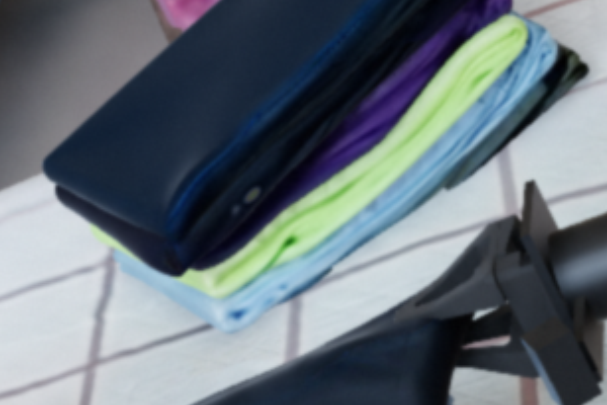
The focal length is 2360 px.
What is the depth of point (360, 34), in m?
1.726
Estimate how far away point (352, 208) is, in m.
1.764
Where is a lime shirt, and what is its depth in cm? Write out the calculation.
Pixel: (305, 222)
Edge pixels: (205, 293), (527, 34)
Span in pixels = sqrt((527 - 205)^2 + (293 - 34)^2) = 413 px
True span: about 31.7 cm
Distance = focal length * true span / span in pixels = 2360 * 31.7 / 413 = 181.1 cm
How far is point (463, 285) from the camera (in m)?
1.317
